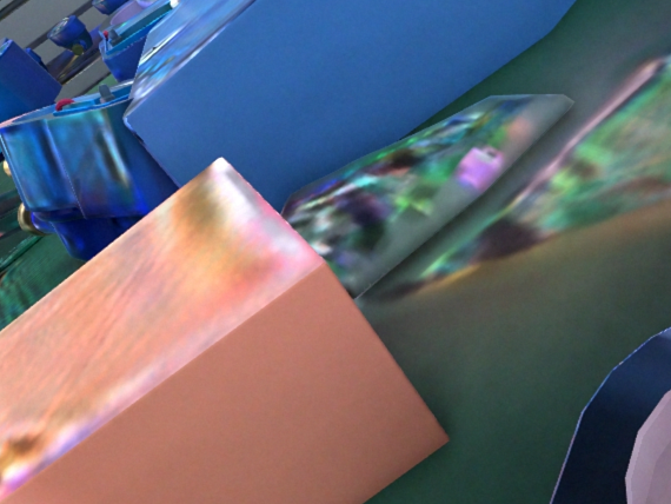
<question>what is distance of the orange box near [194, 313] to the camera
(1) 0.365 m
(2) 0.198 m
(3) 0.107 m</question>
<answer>2</answer>
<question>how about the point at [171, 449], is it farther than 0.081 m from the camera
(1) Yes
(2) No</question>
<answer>1</answer>
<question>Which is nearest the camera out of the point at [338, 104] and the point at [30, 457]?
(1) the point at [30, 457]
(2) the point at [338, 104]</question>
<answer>1</answer>
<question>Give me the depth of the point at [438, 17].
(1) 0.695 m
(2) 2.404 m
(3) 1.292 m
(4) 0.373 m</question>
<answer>4</answer>
